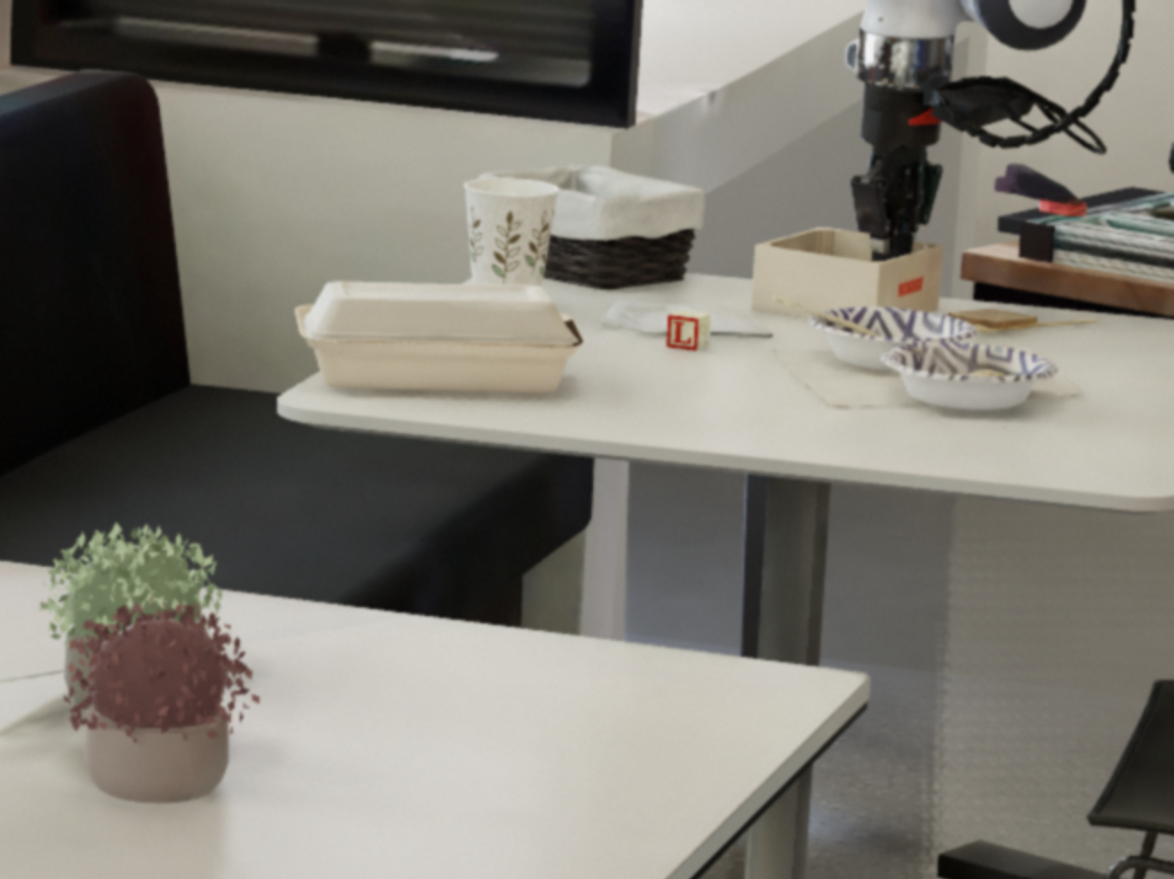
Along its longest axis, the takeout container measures 24 cm.
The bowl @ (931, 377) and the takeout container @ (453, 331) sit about 41 cm from each other.
